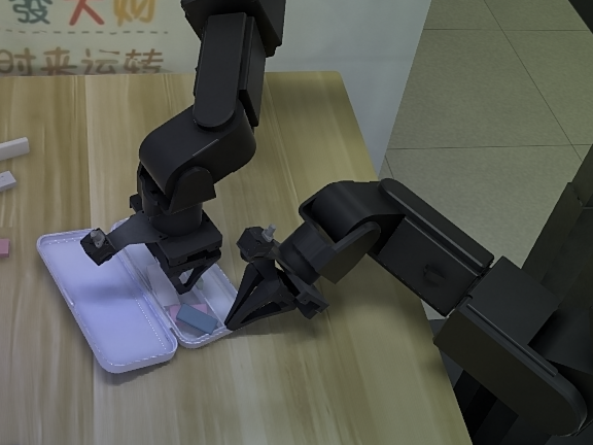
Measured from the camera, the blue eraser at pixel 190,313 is 0.886 metres away.
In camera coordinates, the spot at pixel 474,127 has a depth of 2.444 metres.
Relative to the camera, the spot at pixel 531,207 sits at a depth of 2.235 metres.
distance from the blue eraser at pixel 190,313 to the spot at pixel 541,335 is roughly 0.374 metres
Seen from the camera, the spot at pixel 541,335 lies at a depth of 0.845 metres.
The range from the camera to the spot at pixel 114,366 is 0.818 metres.
